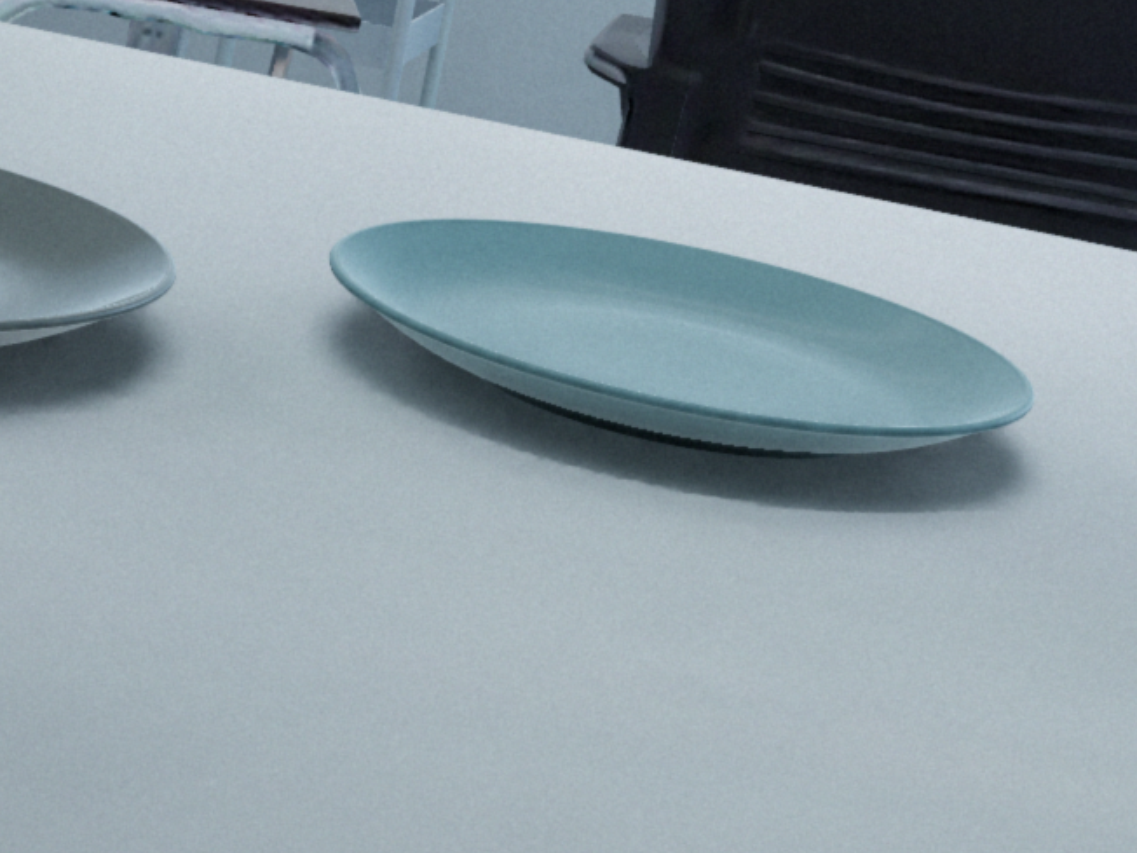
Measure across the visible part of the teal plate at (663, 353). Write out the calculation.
Actual span ≈ 17.4 cm
Opposite edges: (334, 276), (1027, 414)
Span in pixels = √((1027 - 334)² + (414 - 276)²) = 707 px
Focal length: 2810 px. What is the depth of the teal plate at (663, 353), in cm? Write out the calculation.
Distance = focal length · actual span / span in pixels = 2810 · 17.4 / 707 = 69.2 cm
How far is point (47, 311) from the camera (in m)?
0.640
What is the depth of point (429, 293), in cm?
73.4
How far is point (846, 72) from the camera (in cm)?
194.1
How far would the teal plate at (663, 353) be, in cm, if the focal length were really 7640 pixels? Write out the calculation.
Distance = focal length · actual span / span in pixels = 7640 · 17.4 / 707 = 188.0 cm
